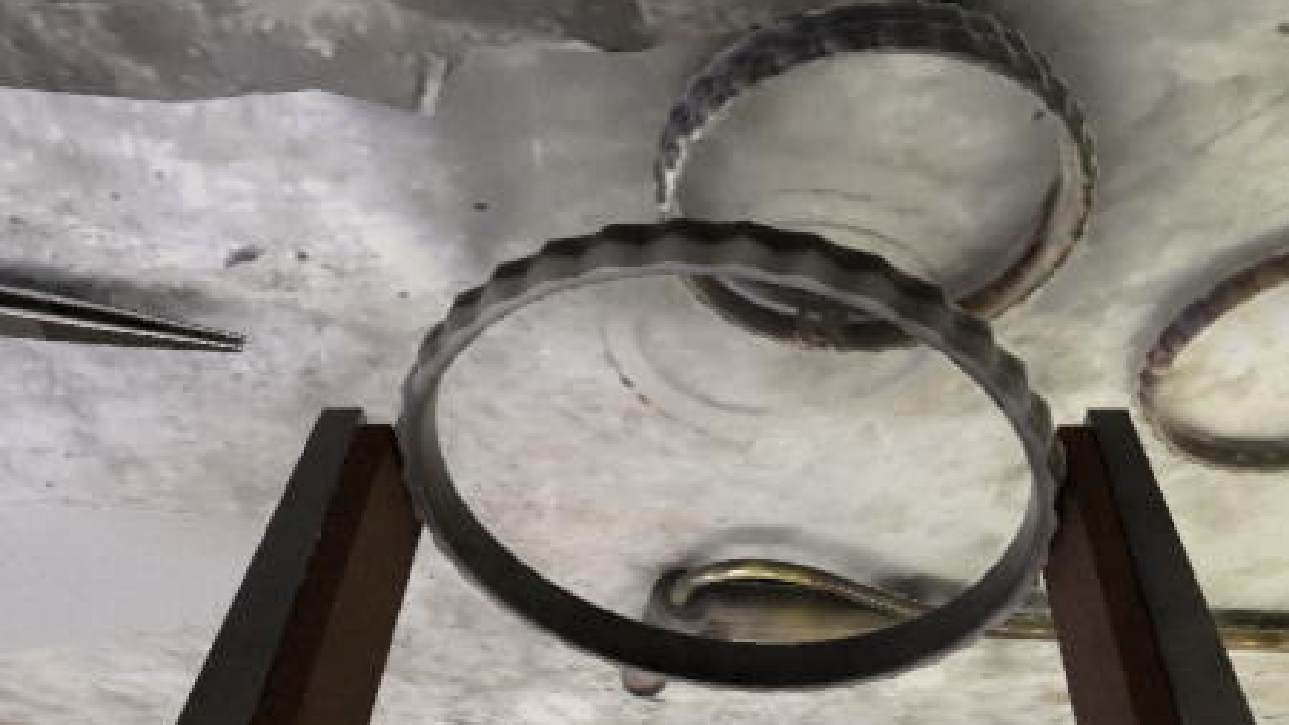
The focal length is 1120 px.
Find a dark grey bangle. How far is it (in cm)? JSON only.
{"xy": [588, 256], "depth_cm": 8.7}
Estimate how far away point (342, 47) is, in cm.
12.5
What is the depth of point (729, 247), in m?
0.09
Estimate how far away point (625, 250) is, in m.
0.09
